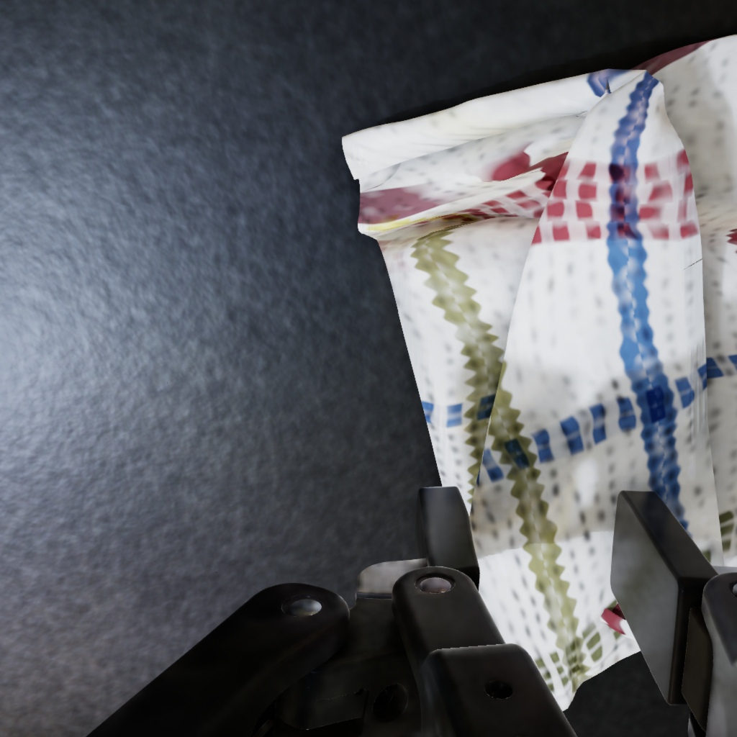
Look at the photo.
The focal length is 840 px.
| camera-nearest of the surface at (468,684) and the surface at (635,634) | surface at (468,684) |
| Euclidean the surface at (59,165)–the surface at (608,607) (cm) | 15.9 |
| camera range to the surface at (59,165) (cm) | 19.3 |
